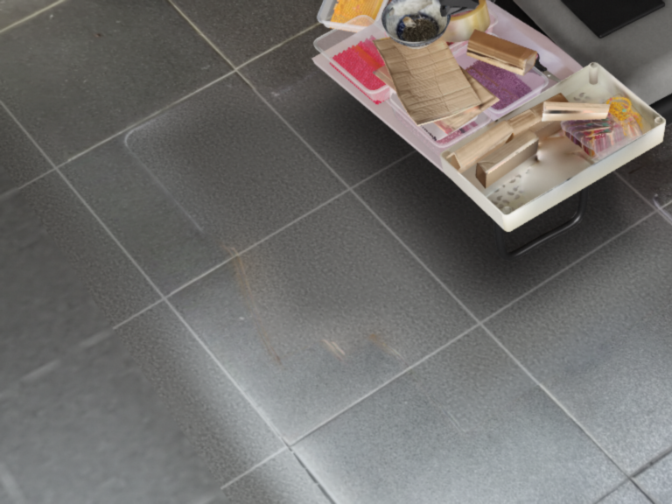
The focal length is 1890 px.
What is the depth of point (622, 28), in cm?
346.3
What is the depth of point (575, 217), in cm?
341.1
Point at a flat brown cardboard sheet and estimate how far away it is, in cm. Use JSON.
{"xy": [456, 118], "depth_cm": 318.6}
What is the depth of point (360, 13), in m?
3.793
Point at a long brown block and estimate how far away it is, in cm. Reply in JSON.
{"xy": [506, 59], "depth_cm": 332.1}
